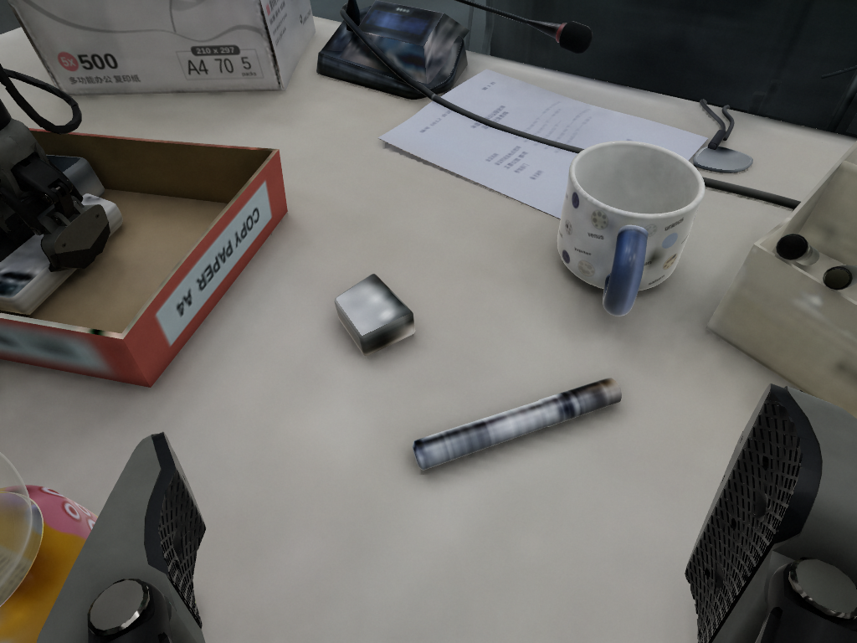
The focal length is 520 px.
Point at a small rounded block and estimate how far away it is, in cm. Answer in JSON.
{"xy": [377, 321], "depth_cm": 38.2}
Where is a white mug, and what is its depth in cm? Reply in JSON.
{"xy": [602, 227], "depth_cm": 37.4}
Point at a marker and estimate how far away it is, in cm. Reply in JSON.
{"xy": [558, 408], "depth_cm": 33.2}
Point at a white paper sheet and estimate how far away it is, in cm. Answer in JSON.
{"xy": [539, 177], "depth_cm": 53.2}
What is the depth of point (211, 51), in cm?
67.8
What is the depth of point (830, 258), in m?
0.39
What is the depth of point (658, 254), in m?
0.38
